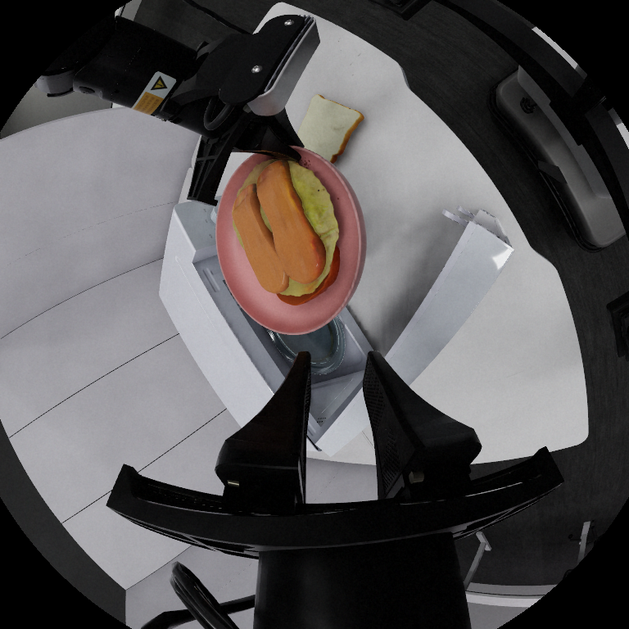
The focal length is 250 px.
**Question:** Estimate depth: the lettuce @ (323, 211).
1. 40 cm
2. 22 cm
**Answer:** 2

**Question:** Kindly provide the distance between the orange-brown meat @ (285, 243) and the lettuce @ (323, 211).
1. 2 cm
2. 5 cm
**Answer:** 2

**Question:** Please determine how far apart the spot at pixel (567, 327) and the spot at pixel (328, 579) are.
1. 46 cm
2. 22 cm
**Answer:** 1

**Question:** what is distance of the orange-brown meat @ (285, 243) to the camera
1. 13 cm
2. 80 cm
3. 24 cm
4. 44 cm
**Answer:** 3

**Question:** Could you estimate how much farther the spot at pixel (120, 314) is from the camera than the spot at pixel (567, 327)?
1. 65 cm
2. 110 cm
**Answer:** 1

